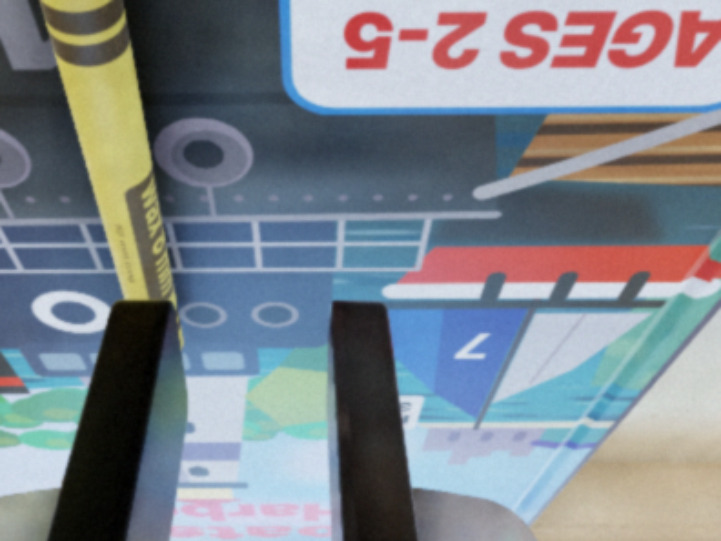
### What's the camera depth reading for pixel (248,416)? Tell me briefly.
Pixel (248,416) sits about 17.1 cm away.

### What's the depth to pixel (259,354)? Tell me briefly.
Somewhere near 14.7 cm.

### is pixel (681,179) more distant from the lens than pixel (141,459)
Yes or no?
yes

